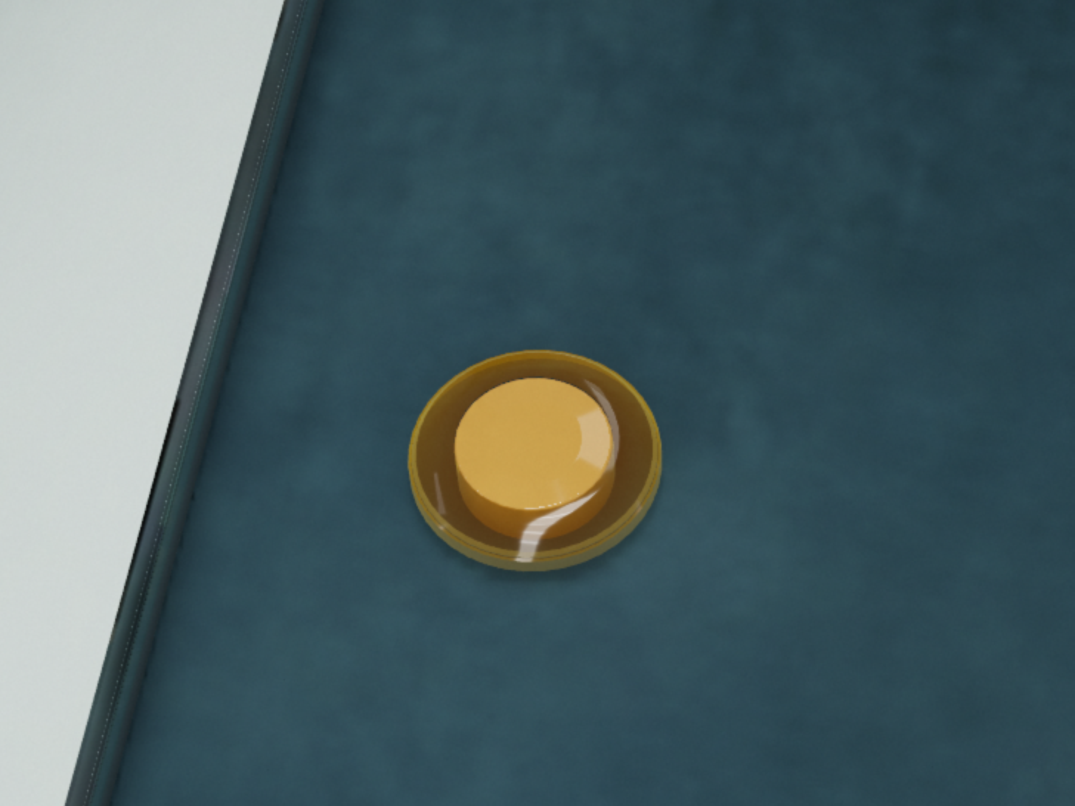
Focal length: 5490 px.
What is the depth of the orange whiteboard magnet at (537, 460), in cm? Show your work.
Real size: about 3.0 cm
Edges: (409, 460), (661, 460)
Apparent size = 661 - 409 = 252 px
Depth = focal length * real size / apparent size = 5490 * 3.0 / 252 = 65.4 cm
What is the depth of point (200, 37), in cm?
68.6
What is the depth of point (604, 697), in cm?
64.1
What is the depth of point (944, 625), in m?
0.642
